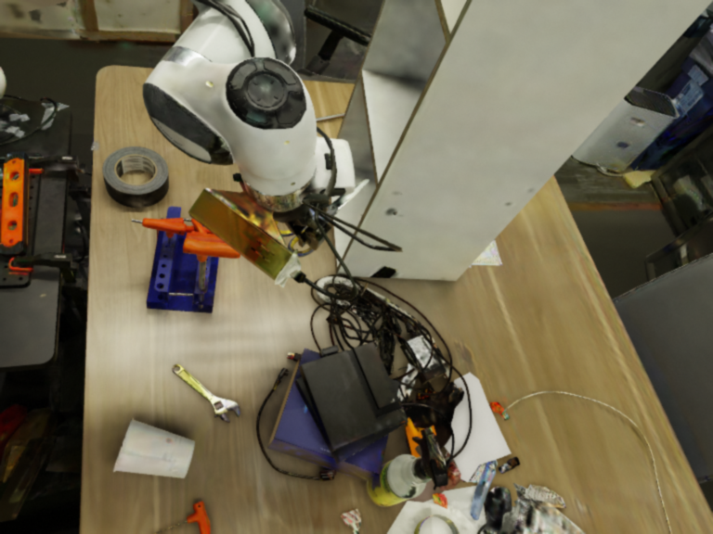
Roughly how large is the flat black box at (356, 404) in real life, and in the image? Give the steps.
True size ≈ 15.4 cm
Opposite edges: (336, 353), (369, 436)
Apparent size = √((369 - 336)² + (436 - 353)²) = 89 px
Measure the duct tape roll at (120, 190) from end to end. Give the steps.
True size ≈ 13.6 cm
Opposite edges: (135, 146), (135, 207)
Apparent size = 207 - 146 = 61 px
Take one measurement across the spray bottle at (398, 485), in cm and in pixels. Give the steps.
True size ≈ 6.7 cm
Opposite edges: (388, 461), (405, 500)
Apparent size = √((405 - 388)² + (500 - 461)²) = 43 px
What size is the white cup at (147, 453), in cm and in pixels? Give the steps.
True size ≈ 11.0 cm
Opposite edges: (121, 444), (188, 468)
Apparent size = √((188 - 121)² + (468 - 444)²) = 71 px
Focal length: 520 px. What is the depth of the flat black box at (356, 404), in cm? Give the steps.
Distance = focal length · true size / apparent size = 520 · 15.4 / 89 = 90.0 cm
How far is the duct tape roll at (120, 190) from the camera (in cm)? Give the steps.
Distance = focal length · true size / apparent size = 520 · 13.6 / 61 = 115.9 cm
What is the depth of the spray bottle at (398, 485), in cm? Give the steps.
Distance = focal length · true size / apparent size = 520 · 6.7 / 43 = 81.0 cm
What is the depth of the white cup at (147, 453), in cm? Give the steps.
Distance = focal length · true size / apparent size = 520 · 11.0 / 71 = 80.6 cm
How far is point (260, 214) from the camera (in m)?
0.606
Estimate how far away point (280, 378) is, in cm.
99.7
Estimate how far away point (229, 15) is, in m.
0.497
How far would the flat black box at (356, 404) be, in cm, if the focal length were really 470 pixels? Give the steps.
Distance = focal length · true size / apparent size = 470 · 15.4 / 89 = 81.3 cm
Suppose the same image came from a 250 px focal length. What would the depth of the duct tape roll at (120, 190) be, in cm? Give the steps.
Distance = focal length · true size / apparent size = 250 · 13.6 / 61 = 55.7 cm
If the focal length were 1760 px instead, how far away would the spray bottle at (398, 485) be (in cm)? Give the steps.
Distance = focal length · true size / apparent size = 1760 · 6.7 / 43 = 274.2 cm
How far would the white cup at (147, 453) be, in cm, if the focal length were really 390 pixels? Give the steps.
Distance = focal length · true size / apparent size = 390 · 11.0 / 71 = 60.4 cm
